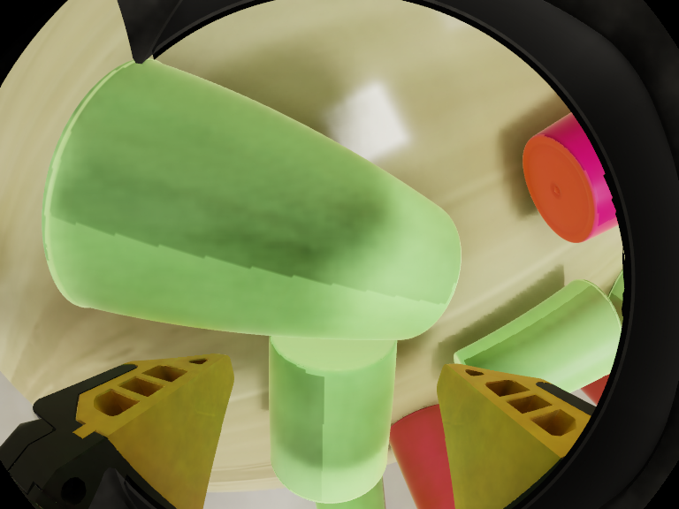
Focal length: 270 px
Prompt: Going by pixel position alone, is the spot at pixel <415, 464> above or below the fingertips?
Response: Below.

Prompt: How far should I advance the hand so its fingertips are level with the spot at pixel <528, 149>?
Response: About 1.8 centimeters.

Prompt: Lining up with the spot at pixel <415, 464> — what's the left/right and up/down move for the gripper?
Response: Right: 4.9 centimeters; down: 9.5 centimeters.

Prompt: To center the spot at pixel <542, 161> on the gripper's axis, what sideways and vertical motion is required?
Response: Right: 7.4 centimeters; up: 7.8 centimeters.

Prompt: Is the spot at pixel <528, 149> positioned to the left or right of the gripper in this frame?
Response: Right.

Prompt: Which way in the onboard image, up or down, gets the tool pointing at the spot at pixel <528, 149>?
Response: Up.

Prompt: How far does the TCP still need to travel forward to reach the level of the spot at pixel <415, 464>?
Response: About 0.8 centimeters.

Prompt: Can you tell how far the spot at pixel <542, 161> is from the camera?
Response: About 7.5 centimeters.

